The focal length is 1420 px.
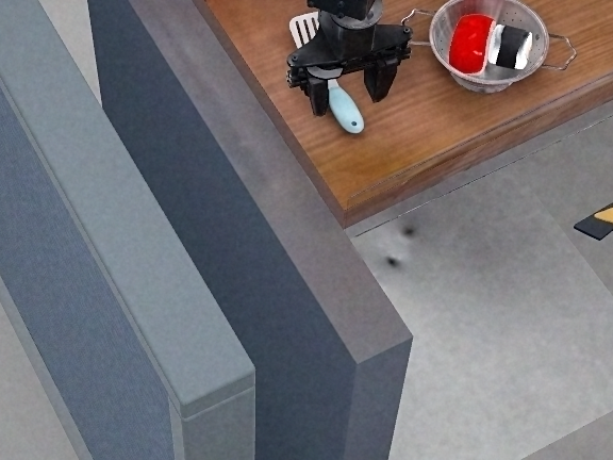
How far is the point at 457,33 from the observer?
1.154 meters

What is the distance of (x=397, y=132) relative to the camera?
114.4 centimetres

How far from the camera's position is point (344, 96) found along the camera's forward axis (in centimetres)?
115.1

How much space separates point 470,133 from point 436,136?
28 millimetres

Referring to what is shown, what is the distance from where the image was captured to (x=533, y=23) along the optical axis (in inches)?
46.06

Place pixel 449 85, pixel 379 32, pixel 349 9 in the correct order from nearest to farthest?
1. pixel 349 9
2. pixel 379 32
3. pixel 449 85

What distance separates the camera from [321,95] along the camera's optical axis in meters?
1.099

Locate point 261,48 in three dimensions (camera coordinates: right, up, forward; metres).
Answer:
(-0.038, 0.152, 1.186)

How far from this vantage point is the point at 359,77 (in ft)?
3.849

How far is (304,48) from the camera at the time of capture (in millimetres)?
1079

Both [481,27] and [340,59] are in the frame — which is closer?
[340,59]

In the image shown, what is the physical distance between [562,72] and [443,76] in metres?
0.100

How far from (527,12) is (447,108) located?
0.105 m

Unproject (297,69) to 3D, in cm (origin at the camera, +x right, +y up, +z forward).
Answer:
(-0.7, 12.2, 108.0)

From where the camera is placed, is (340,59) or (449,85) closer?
(340,59)

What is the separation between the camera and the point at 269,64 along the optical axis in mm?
1177

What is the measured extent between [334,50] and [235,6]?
0.551ft
